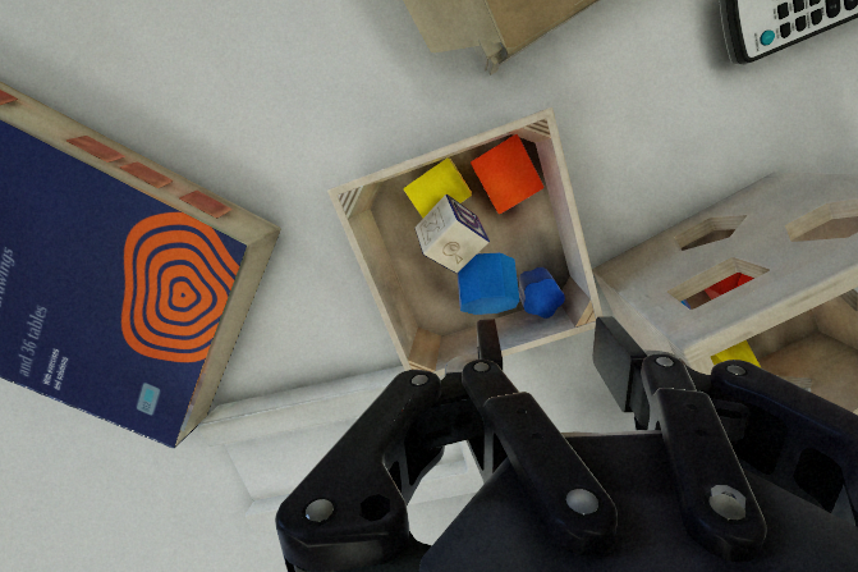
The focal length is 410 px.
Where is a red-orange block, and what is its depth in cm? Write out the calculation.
Position in the image: (501, 181)
Edge pixels: (493, 148), (522, 200)
Apparent size = sqrt((522 - 493)**2 + (200 - 148)**2) = 60 px
Physical size ~ 3.8 cm
Distance from the camera = focal length * physical size / apparent size = 410 * 3.8 / 60 = 26.0 cm
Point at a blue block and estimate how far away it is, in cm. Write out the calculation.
Position in the image: (492, 284)
Edge pixels: (457, 285), (517, 281)
Apparent size = sqrt((517 - 457)**2 + (285 - 281)**2) = 60 px
Physical size ~ 3.8 cm
Distance from the camera = focal length * physical size / apparent size = 410 * 3.8 / 60 = 26.0 cm
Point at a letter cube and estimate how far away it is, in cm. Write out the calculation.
Position in the image: (444, 243)
Edge pixels: (428, 213), (473, 257)
Apparent size = sqrt((473 - 428)**2 + (257 - 213)**2) = 63 px
Physical size ~ 3.9 cm
Distance from the camera = focal length * physical size / apparent size = 410 * 3.9 / 63 = 25.4 cm
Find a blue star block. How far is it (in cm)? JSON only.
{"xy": [533, 296], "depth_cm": 27.9}
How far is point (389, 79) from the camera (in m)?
0.269
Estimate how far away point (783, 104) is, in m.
0.273
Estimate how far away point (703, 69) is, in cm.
26.6
